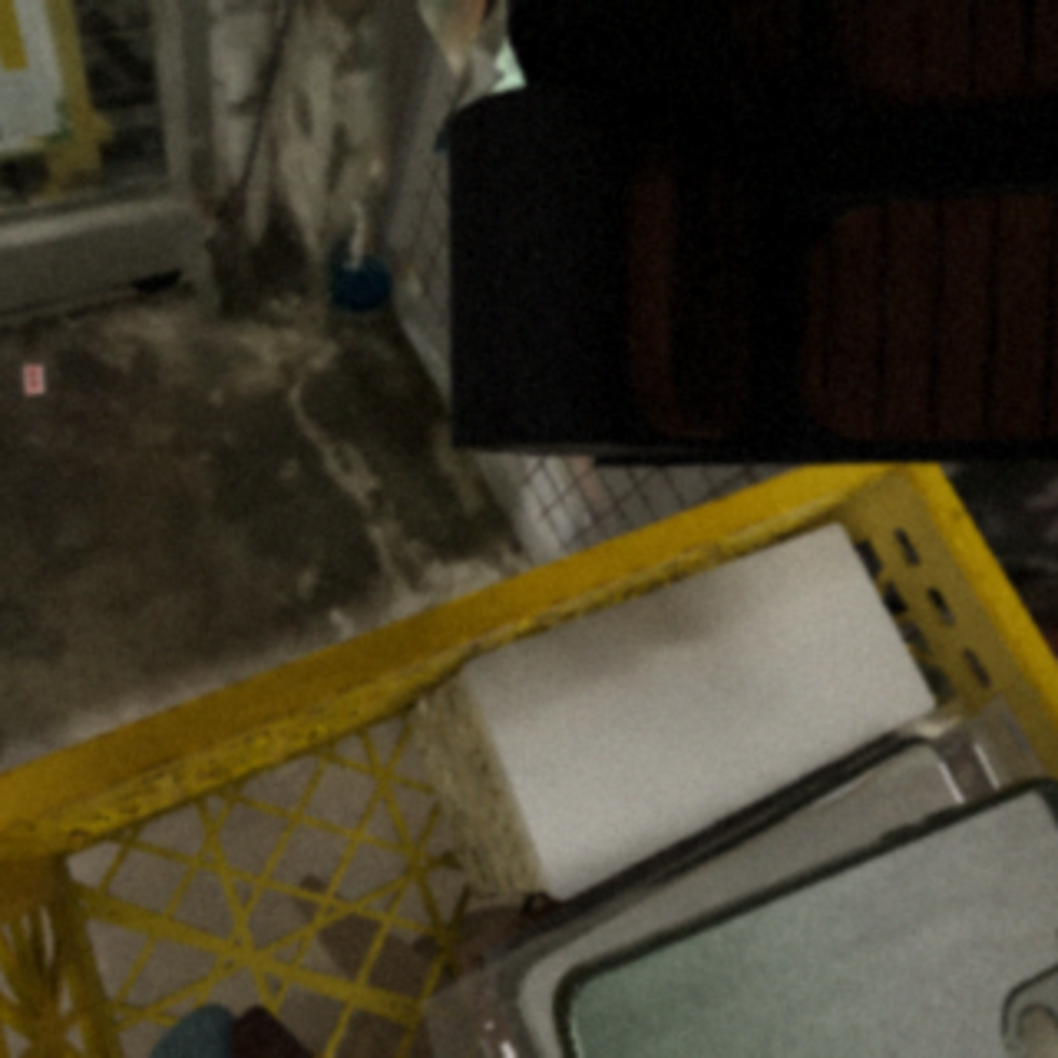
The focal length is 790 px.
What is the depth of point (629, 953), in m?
0.187
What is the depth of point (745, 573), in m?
0.286
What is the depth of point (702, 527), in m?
0.247
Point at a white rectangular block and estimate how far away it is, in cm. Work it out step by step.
Position in the image: (768, 699)
Edge pixels: (638, 598), (746, 806)
Span in the image = √((746 − 638)² + (806 − 598)²) = 234 px
Actual span ≈ 7.4 cm
Depth = focal length × actual span / span in the image = 790 × 7.4 / 234 = 25.0 cm
